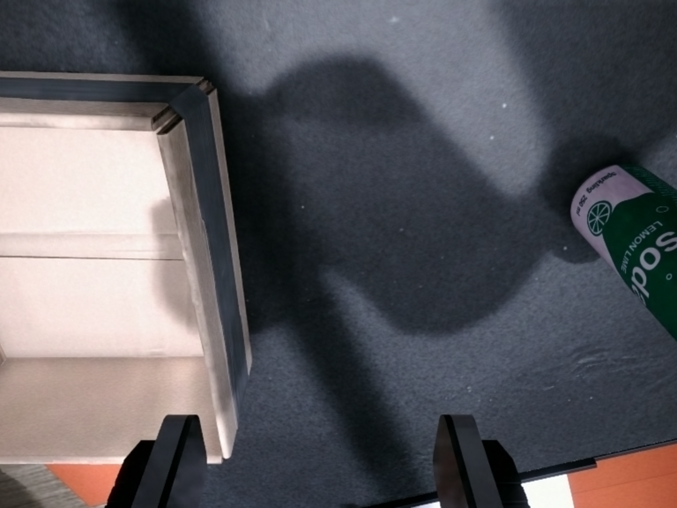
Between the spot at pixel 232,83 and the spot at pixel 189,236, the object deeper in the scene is the spot at pixel 232,83.
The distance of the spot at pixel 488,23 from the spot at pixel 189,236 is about 0.194 m.
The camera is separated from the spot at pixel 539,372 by 0.401 m.
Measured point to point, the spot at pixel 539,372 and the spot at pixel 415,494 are 0.184 m apart.
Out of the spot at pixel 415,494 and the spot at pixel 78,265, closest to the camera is the spot at pixel 78,265.
